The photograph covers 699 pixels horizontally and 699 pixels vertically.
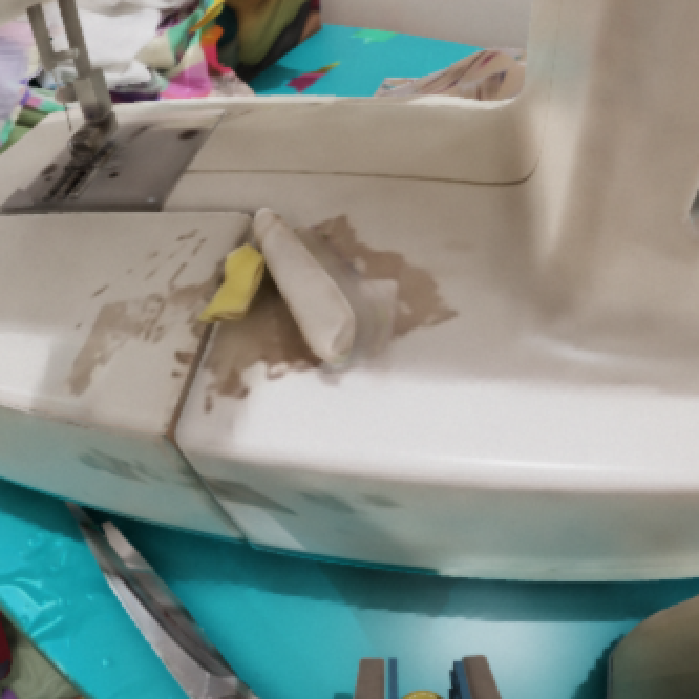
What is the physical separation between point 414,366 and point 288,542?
0.269ft

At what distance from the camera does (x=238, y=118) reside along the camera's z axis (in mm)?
212

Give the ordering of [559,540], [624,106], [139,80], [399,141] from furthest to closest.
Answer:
[139,80], [399,141], [559,540], [624,106]

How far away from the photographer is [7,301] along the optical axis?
0.150 m

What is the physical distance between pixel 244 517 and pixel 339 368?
0.062 metres

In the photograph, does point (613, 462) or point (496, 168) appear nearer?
point (613, 462)

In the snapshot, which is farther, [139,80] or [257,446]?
[139,80]

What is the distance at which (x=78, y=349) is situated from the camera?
0.133 meters

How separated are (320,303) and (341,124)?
0.373 feet

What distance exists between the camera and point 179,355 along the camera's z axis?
0.417ft

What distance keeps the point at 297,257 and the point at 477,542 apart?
3.63 inches

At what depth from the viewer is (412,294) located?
13.7 cm

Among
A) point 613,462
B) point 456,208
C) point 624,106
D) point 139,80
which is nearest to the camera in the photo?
point 624,106

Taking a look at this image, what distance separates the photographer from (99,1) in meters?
0.332

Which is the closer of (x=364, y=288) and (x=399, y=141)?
(x=364, y=288)

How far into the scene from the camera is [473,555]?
148 millimetres

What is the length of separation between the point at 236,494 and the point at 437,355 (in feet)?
0.214

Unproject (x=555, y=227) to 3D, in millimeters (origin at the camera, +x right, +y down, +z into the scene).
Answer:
(50, -30, 120)

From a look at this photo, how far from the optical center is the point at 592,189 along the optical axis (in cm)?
9.8

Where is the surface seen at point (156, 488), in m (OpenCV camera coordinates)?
(-0.056, 0.040, 0.143)

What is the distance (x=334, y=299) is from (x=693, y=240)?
0.084 m

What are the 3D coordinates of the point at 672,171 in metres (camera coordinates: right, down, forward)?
(0.064, -0.035, 0.086)

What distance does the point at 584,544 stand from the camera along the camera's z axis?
0.432 feet
